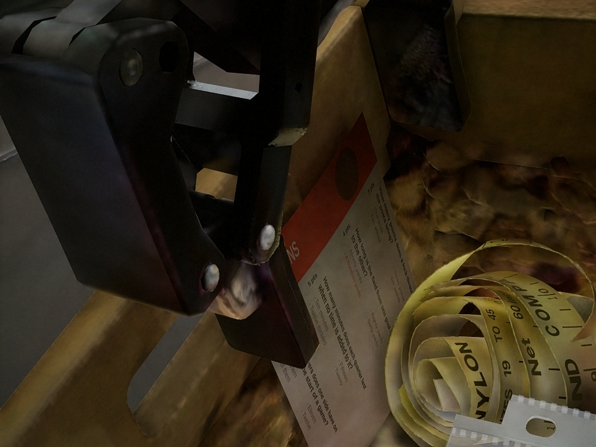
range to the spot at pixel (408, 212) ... 35.5 centimetres
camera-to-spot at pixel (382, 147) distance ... 34.0 centimetres
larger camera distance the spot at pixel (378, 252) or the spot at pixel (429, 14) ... the spot at pixel (378, 252)
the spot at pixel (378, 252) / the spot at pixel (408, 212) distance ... 2.8 centimetres
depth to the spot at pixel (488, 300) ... 32.8 centimetres
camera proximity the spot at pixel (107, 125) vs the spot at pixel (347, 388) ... the spot at pixel (107, 125)
